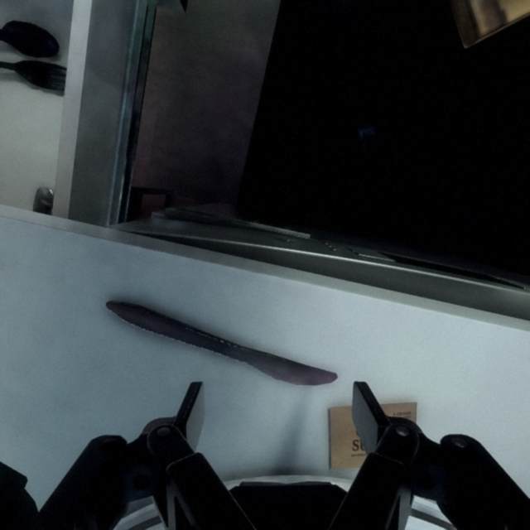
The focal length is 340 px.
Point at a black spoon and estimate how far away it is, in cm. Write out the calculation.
Location: (32, 38)
Edge pixels: (23, 54), (36, 25)
Apparent size = √((36 − 23)² + (54 − 25)²) = 32 px
Real size ≈ 3.2 cm
Distance from the camera = focal length × real size ÷ apparent size = 340 × 3.2 ÷ 32 = 34.0 cm
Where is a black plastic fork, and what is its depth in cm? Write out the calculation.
Location: (41, 69)
Edge pixels: (30, 83), (35, 60)
Apparent size = √((35 − 30)² + (83 − 60)²) = 24 px
Real size ≈ 2.2 cm
Distance from the camera = focal length × real size ÷ apparent size = 340 × 2.2 ÷ 24 = 31.2 cm
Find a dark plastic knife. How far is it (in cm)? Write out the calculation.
Location: (290, 367)
Edge pixels: (106, 306), (326, 383)
Apparent size = √((326 − 106)² + (383 − 306)²) = 233 px
Real size ≈ 15.5 cm
Distance from the camera = focal length × real size ÷ apparent size = 340 × 15.5 ÷ 233 = 22.6 cm
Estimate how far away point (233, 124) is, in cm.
102.0
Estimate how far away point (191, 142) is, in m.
1.029
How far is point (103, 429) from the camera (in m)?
0.241
